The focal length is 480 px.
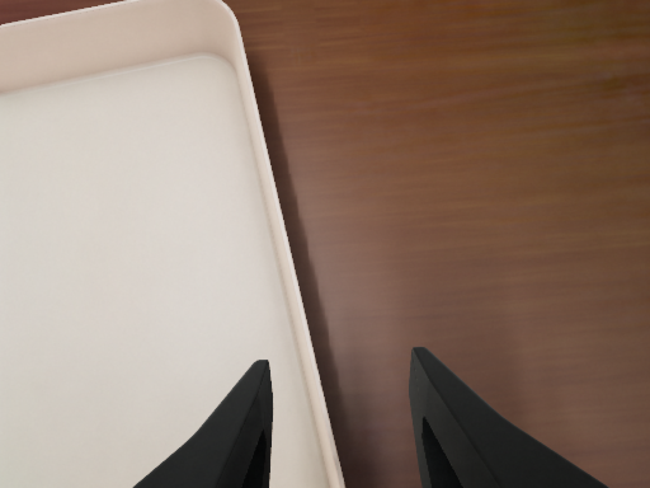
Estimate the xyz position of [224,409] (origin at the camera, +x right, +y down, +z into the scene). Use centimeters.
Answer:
(-1.8, 2.9, 8.4)

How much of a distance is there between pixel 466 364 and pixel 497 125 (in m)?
0.128

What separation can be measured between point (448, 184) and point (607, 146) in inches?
3.51

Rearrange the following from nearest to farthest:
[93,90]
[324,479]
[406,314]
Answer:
[324,479] → [406,314] → [93,90]

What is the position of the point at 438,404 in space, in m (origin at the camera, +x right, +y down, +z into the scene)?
(0.019, 0.028, 0.083)

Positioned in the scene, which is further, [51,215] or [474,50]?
[474,50]

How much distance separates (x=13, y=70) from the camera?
0.244 metres

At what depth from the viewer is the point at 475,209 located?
0.250 m

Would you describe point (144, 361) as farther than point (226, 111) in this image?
No

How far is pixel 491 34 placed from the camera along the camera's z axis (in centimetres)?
27.3

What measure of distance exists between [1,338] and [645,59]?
0.367 m

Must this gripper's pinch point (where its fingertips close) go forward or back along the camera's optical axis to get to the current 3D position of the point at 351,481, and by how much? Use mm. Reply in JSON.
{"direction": "forward", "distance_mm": 110}

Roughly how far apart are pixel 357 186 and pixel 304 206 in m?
0.030

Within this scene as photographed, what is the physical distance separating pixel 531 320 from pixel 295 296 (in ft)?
0.400

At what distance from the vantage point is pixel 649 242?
247 millimetres

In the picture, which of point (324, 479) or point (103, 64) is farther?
point (103, 64)

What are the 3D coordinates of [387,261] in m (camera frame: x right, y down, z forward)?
(0.032, 0.009, 0.244)

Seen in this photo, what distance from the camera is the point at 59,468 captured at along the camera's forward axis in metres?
0.217

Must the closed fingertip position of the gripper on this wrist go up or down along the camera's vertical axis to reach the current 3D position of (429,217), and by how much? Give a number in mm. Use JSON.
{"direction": "up", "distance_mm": 43}

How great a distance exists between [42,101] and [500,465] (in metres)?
0.281

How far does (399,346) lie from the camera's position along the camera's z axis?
0.234 meters

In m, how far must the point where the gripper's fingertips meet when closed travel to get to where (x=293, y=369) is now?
0.121

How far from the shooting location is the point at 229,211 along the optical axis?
244 mm

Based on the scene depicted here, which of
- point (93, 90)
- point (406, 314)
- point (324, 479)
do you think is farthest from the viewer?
point (93, 90)

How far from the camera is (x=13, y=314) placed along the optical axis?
232 millimetres

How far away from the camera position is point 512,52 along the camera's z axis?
10.67 inches

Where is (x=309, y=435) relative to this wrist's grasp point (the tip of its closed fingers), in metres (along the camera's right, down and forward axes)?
(-0.011, 0.057, 0.110)
